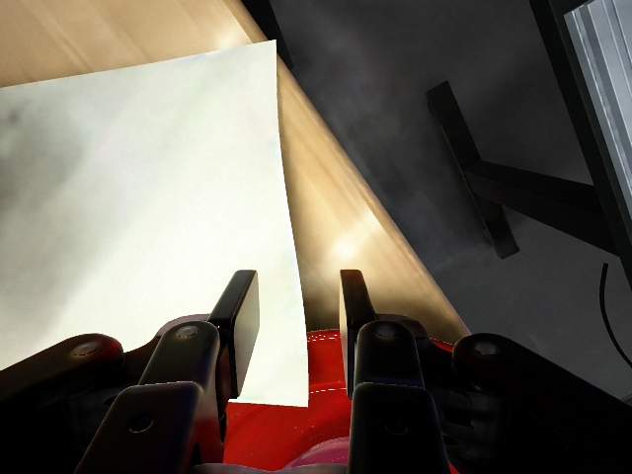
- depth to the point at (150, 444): 4.4 centimetres
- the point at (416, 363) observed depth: 6.7 centimetres
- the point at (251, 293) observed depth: 10.9 centimetres
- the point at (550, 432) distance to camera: 6.6 centimetres
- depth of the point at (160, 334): 8.7 centimetres
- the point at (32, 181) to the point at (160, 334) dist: 13.7 centimetres
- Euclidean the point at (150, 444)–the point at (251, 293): 6.5 centimetres
